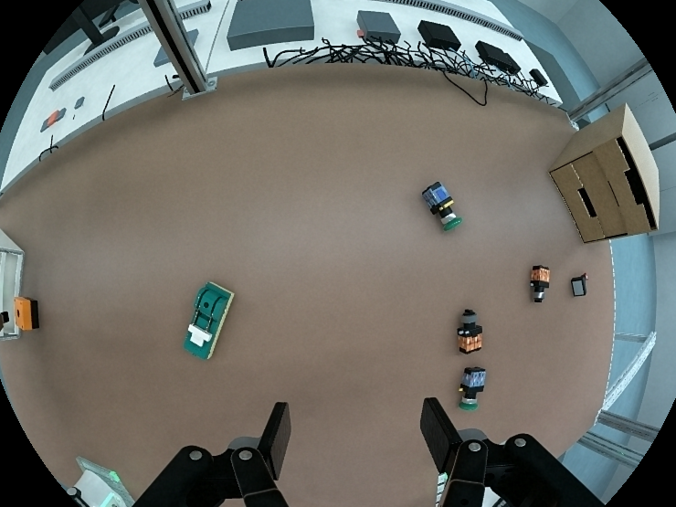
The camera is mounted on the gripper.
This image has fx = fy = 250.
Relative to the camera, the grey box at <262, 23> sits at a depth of 0.406 m.
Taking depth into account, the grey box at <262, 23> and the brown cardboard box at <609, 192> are 0.924 m apart.
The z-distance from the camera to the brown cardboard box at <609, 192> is 0.322 m.
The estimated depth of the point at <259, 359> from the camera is 0.370 m.
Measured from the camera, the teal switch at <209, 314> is 0.333 m away.
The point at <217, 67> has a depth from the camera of 0.435 m.
